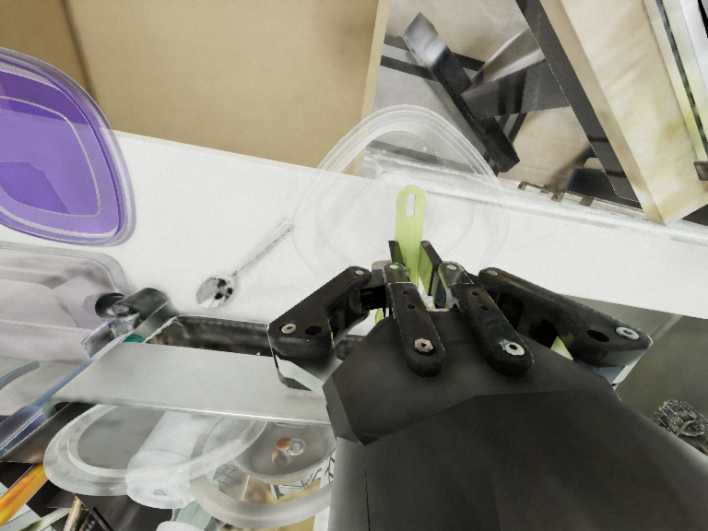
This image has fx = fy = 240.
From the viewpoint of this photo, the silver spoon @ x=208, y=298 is 304 mm away.
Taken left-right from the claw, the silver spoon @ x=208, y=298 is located 224 mm to the left.
